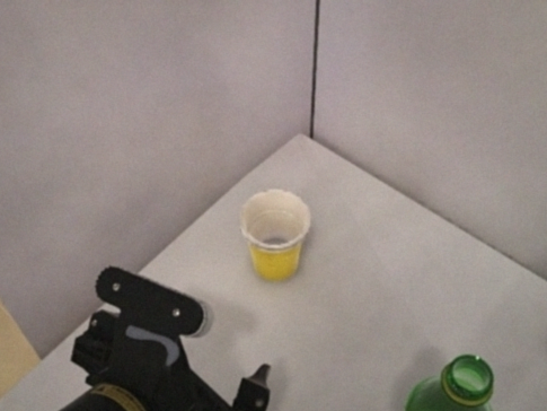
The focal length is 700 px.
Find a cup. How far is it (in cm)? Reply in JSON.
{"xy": [282, 224], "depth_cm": 76.1}
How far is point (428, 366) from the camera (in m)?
0.695
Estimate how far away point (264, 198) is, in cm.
73.2
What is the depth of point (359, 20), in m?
0.712
